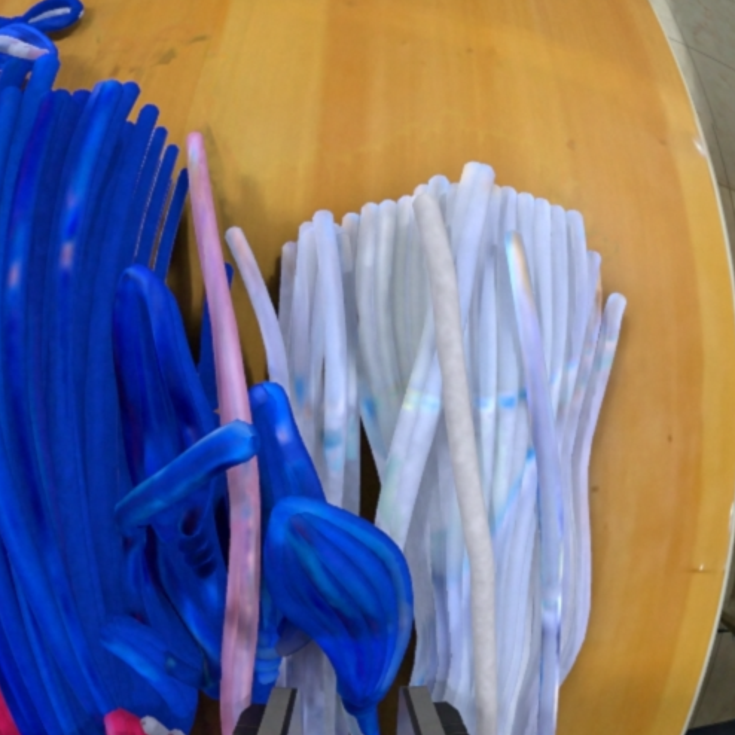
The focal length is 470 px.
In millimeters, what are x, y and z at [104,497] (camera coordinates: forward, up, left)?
(101, -32, 65)

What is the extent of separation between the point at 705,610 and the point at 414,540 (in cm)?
14.3

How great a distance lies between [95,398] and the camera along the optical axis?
99 mm

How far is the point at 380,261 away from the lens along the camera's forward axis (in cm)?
12.5

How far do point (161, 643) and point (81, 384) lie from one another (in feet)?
0.237

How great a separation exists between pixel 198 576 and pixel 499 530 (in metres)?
0.077

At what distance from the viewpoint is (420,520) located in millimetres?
116

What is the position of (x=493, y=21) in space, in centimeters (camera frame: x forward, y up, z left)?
(16.6, 15.5, -5.8)

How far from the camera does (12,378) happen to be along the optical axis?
0.235ft

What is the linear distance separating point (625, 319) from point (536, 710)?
14.0 cm

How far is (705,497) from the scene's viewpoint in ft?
0.483

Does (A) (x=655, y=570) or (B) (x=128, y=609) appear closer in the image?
(B) (x=128, y=609)

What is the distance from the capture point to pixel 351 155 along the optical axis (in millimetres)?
153

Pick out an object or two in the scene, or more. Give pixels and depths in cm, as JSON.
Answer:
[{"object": "light pink pipe cleaner", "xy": [237, 659], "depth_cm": 10.0}, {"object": "blue strand", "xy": [140, 586], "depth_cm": 10.8}, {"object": "white pipe cleaner", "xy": [451, 374], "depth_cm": 10.1}, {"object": "blue petal", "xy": [339, 588], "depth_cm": 9.7}]

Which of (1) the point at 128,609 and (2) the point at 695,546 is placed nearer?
(1) the point at 128,609

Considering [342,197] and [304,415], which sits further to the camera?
[342,197]

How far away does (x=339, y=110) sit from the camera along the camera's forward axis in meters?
0.155

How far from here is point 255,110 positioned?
0.154 m
